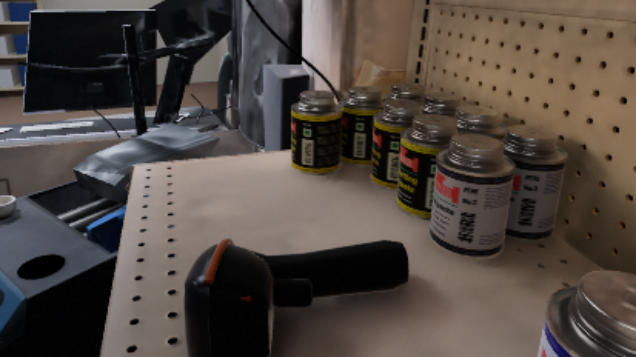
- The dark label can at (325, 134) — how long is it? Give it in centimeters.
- 10.7 centimeters.
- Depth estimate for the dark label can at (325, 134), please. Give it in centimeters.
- 54.8 centimeters.
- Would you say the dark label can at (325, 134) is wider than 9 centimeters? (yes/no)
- No.
